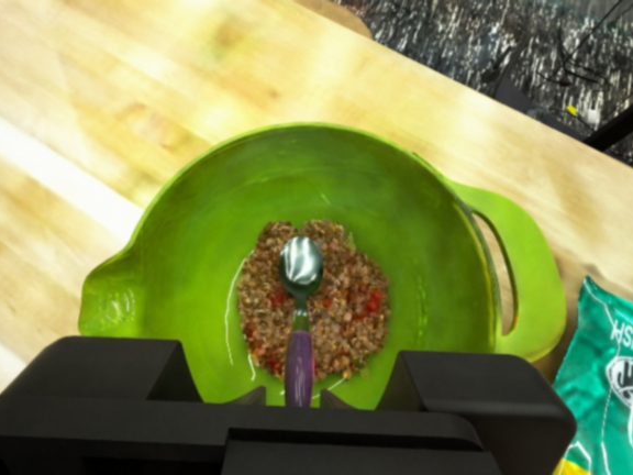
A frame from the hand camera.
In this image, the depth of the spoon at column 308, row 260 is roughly 24.9 centimeters.
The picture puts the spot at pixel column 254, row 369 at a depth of 22.4 centimeters.
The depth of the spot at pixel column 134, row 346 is 4.8 centimeters.
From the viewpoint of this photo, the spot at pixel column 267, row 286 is 24.0 centimeters away.
